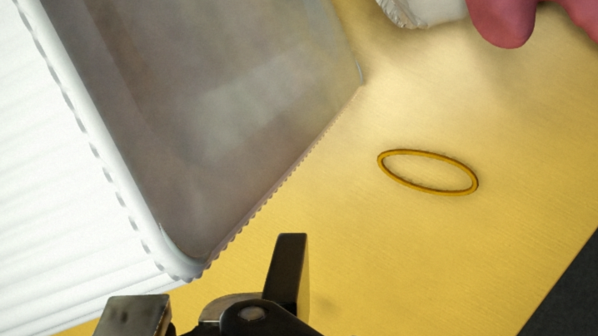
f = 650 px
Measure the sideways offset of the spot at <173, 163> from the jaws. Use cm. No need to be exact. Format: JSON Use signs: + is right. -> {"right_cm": -8}
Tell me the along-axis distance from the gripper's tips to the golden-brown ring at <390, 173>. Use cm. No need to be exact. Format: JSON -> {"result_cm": 24}
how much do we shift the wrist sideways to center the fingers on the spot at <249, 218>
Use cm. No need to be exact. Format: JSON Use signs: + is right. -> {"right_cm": -6}
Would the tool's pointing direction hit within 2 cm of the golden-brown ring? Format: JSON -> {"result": false}
